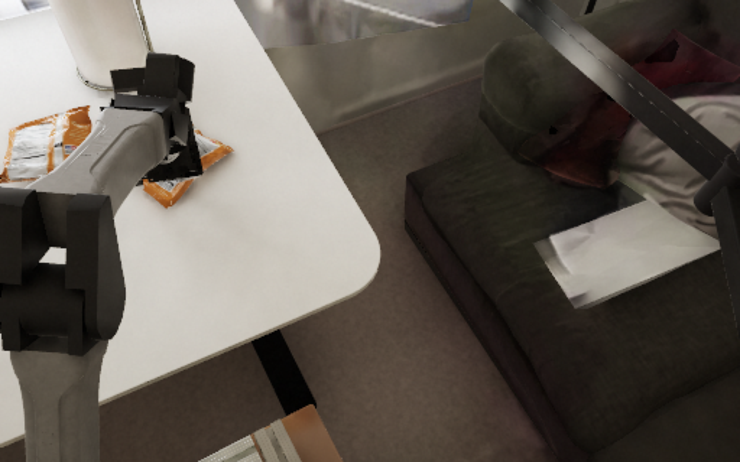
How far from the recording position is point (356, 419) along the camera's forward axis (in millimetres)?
1539

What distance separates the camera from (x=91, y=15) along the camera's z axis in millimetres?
949

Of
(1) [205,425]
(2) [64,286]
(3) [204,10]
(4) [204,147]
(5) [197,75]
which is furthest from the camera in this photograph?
(1) [205,425]

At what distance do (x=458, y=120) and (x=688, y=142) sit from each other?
5.364 feet

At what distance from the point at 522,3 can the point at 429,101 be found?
1580mm

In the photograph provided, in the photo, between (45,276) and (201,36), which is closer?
(45,276)

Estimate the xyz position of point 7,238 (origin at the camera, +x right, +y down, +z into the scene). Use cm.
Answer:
(-28.7, 0.6, 49.3)

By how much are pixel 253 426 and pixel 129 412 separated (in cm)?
30.6

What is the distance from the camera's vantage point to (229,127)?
3.451 ft

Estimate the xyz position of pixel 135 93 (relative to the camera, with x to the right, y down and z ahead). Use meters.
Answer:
(-0.410, -0.241, 1.083)

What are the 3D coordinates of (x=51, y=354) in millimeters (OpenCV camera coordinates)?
(-263, 102, 512)

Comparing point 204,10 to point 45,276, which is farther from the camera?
point 204,10

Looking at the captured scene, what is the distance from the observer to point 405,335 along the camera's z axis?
1.668 metres

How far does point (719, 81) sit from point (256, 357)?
1.262 m

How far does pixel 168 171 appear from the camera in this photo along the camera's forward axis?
86.1 cm

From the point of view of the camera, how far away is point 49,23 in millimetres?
1166

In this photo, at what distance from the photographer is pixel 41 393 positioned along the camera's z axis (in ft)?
1.705

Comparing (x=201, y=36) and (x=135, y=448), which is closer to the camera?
(x=201, y=36)

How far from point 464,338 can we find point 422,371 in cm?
15.2

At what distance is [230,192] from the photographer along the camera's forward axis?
0.979m

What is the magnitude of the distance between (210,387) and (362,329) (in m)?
0.416

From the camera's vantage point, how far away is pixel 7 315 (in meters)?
0.501

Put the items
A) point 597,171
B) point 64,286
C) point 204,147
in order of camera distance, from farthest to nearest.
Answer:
point 597,171 → point 204,147 → point 64,286
